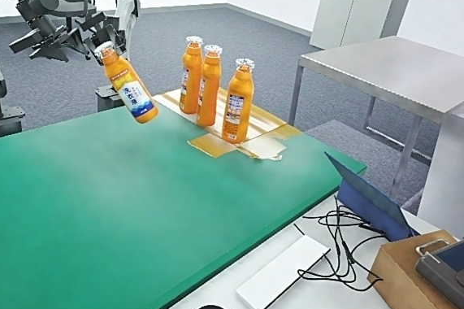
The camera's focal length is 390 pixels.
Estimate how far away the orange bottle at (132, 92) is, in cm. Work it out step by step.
Real size ≈ 25.8 cm
Opposite edges: (109, 56), (150, 120)
Size in pixels = √((150 - 109)² + (120 - 56)²) = 76 px
Depth = focal length × real size / size in pixels = 390 × 25.8 / 76 = 132.4 cm
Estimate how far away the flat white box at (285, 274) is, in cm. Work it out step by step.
Real size ≈ 7.1 cm
Opposite edges: (273, 261), (294, 283)
Size in pixels = √((294 - 273)² + (283 - 261)²) = 30 px
Depth = focal length × real size / size in pixels = 390 × 7.1 / 30 = 92.3 cm
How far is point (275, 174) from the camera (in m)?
1.25
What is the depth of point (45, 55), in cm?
113.0
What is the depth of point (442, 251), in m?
0.83
